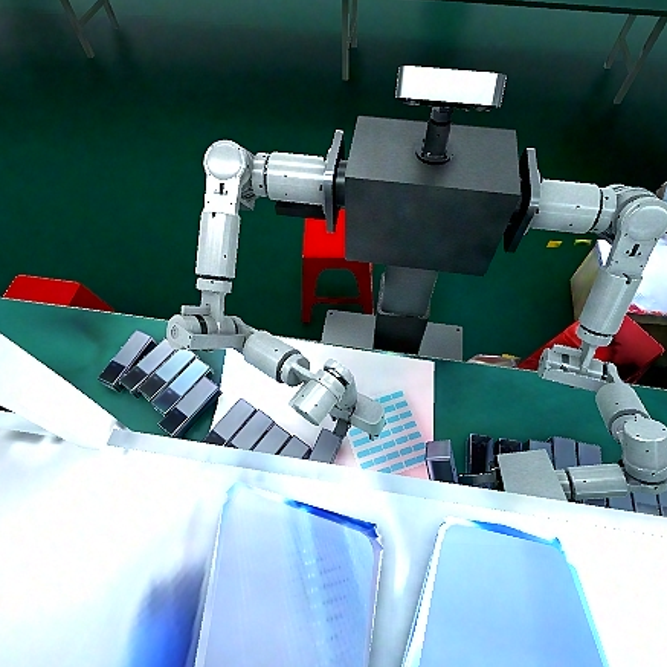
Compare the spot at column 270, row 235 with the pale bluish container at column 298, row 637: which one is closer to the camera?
The pale bluish container at column 298, row 637.
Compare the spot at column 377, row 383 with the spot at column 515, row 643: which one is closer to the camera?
The spot at column 515, row 643.
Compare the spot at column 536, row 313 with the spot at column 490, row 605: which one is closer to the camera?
The spot at column 490, row 605.
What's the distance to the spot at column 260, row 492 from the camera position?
578 mm.
